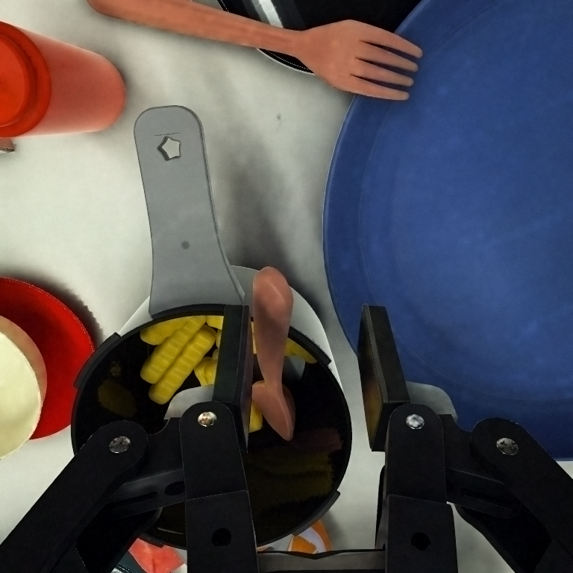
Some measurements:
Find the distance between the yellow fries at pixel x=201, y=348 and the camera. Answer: 27.2 cm.
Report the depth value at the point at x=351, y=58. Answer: 20.5 cm.
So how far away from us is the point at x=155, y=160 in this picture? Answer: 18.6 cm.
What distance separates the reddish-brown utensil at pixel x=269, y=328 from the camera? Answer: 17.0 cm.
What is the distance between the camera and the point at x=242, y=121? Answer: 25.2 cm.
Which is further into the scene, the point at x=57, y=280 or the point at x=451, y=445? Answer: The point at x=57, y=280.
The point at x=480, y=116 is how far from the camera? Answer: 24.8 cm.
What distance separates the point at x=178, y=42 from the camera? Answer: 24.1 cm.
